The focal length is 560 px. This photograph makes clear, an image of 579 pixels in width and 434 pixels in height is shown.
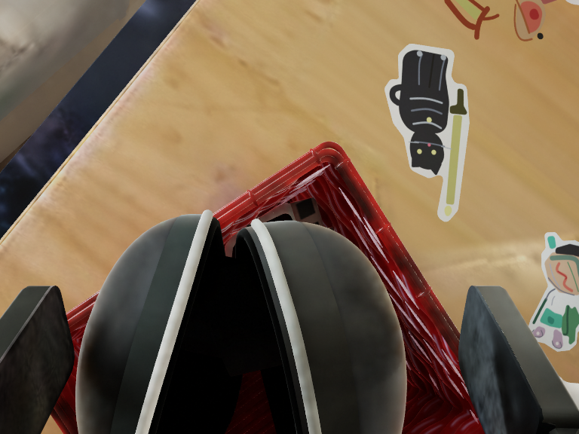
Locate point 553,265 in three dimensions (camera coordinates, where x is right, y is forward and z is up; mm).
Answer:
(147, 310, -27)

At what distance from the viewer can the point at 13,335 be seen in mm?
99

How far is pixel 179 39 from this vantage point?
0.280 m

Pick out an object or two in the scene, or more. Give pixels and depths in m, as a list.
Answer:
- black case (326, 314): 0.109 m

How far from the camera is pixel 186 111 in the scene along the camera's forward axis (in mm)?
278

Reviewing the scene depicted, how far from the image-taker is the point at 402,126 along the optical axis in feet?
0.982

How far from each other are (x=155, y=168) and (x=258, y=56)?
0.078 m

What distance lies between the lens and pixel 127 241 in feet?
0.880

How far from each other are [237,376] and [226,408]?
0.58 inches

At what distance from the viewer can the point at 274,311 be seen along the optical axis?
0.109m

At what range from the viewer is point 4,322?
10.2 cm

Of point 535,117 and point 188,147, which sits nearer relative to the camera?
point 188,147

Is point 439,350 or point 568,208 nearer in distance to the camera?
point 439,350

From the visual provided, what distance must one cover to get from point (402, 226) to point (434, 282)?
35mm

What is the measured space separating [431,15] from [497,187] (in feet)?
0.334

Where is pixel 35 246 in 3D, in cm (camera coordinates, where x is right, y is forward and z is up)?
(-11.9, 26.0, -1.4)

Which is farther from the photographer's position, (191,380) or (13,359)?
(191,380)

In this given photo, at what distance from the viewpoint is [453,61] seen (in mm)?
308
